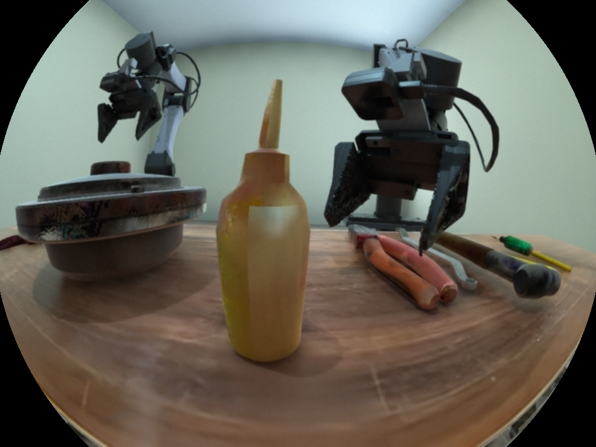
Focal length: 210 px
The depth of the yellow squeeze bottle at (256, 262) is 0.065 m.
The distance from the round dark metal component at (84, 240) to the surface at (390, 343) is 0.180 m.
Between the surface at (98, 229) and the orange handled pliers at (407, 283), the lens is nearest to the surface at (98, 229).
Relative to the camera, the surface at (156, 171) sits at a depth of 0.467 m.
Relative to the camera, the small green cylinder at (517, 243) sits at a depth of 0.199 m.
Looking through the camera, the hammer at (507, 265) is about 0.120 m away.
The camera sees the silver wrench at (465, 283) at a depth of 0.135 m.
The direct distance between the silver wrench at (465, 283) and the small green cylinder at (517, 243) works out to 0.212 m.
